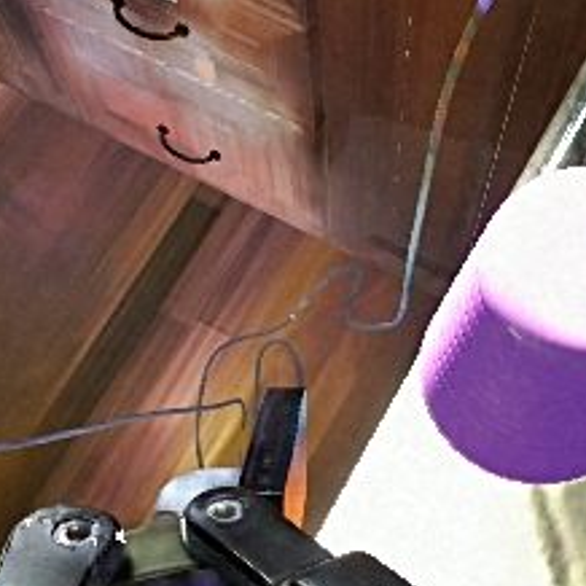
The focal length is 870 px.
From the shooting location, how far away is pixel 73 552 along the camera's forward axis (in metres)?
0.103

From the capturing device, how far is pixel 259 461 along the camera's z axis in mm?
128

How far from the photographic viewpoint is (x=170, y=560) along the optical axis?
109 millimetres

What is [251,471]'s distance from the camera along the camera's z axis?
125 mm

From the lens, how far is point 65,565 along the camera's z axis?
10.1 cm

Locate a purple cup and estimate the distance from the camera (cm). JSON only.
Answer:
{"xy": [514, 353], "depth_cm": 21.4}

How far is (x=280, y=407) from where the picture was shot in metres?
0.145

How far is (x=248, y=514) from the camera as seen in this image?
0.362 feet
